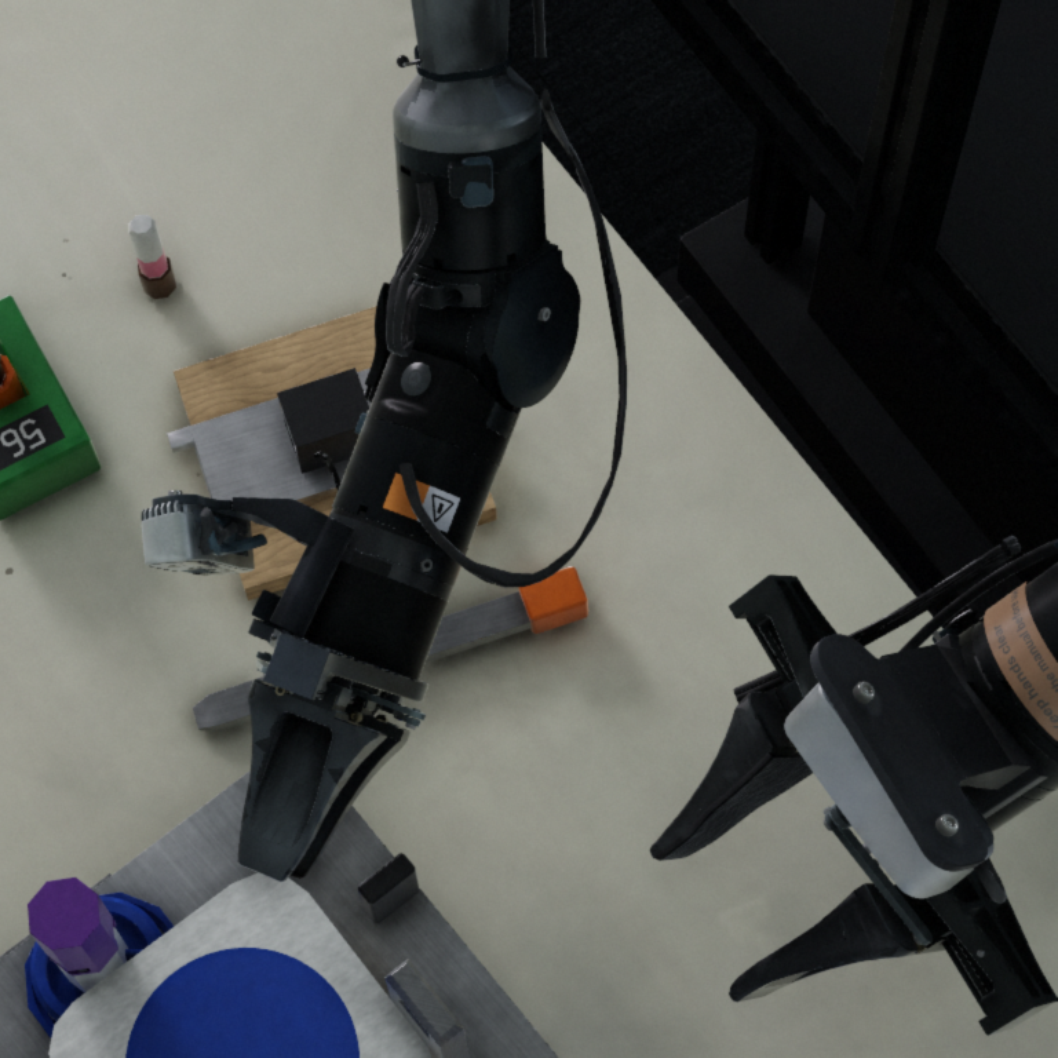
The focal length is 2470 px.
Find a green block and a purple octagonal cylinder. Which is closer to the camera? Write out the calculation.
Green block: pixel (37, 436), depth ≈ 115.2 cm
Purple octagonal cylinder: pixel (53, 912), depth ≈ 93.4 cm
Depths: 93.4 < 115.2
Closer to the camera: purple octagonal cylinder
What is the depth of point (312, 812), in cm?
96.2
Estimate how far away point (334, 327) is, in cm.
118.3
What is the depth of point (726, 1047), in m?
1.04
